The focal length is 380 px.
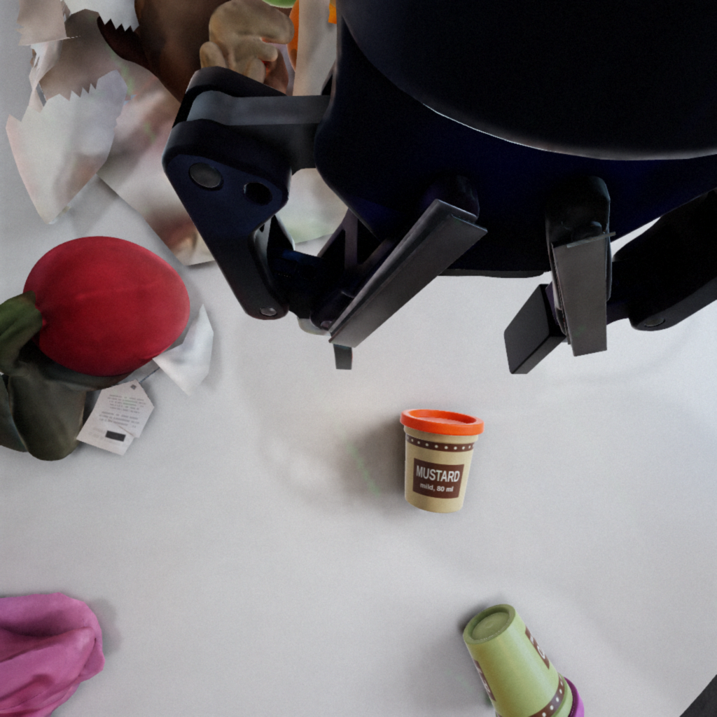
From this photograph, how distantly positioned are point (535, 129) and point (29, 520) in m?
0.343

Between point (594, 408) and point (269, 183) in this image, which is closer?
point (269, 183)

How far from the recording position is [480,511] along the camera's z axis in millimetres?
262

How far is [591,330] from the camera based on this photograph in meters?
0.107

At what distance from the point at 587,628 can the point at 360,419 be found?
0.677ft

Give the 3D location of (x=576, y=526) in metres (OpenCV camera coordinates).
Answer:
(0.151, 0.116, 0.264)

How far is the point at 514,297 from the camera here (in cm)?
28.3

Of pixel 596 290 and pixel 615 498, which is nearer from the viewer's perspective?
pixel 596 290

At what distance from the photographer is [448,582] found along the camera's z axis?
256mm

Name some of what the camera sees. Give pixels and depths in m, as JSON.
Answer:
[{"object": "red toy vegetable", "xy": [62, 343], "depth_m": 0.192}, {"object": "green container", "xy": [498, 668], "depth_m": 0.215}, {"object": "beige cup", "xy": [442, 468], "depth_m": 0.223}]

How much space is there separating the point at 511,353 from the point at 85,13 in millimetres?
387

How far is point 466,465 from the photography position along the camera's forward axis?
8.99 inches

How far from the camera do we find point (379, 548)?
257 millimetres

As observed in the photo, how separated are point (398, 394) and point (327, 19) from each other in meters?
0.209

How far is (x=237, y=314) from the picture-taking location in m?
0.274

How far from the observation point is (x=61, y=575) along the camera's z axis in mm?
248

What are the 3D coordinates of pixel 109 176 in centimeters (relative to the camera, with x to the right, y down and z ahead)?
(-18.1, -13.2, 27.7)

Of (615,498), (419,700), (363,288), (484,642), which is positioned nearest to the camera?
(363,288)
